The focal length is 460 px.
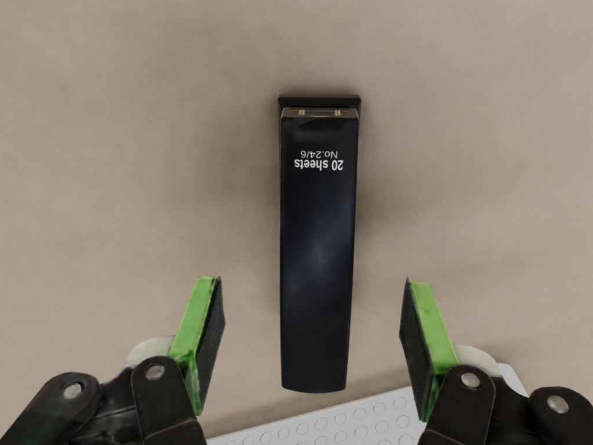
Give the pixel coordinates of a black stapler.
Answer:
(306, 299)

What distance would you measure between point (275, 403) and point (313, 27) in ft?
0.704

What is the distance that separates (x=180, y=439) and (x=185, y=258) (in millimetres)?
146

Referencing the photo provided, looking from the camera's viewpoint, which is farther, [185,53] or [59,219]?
[59,219]

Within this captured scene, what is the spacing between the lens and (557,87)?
186mm

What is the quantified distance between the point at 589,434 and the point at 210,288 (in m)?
0.105

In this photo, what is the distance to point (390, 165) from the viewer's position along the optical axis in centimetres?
20.5

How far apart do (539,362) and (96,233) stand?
0.247m

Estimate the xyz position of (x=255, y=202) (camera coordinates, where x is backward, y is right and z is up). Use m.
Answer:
(-0.216, -0.019, 0.009)

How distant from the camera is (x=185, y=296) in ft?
0.805

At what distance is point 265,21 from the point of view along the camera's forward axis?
17.8cm

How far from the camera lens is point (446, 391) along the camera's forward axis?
0.108 metres

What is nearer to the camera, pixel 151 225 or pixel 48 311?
pixel 151 225

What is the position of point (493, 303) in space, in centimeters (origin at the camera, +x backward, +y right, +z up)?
(-24.0, 10.2, -4.2)

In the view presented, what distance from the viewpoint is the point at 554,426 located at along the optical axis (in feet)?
0.329

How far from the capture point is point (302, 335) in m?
0.182

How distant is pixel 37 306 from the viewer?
0.253 m
